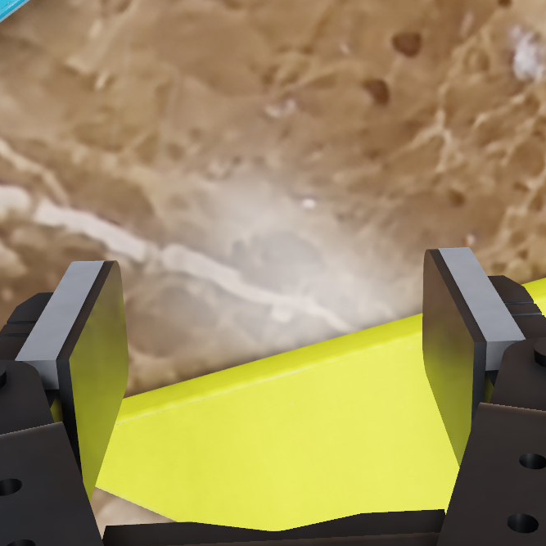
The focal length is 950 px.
how far past the spot at x=537, y=472 is the spot at x=177, y=186, depth-wise
Answer: 11.9 cm.
how far between the spot at x=537, y=472 and the spot at x=399, y=66
Answer: 12.4 cm.
What's the camera depth reading for the spot at x=399, y=66?
Answer: 19.0 cm.
depth from camera for the spot at x=330, y=491
Answer: 21.6 cm.
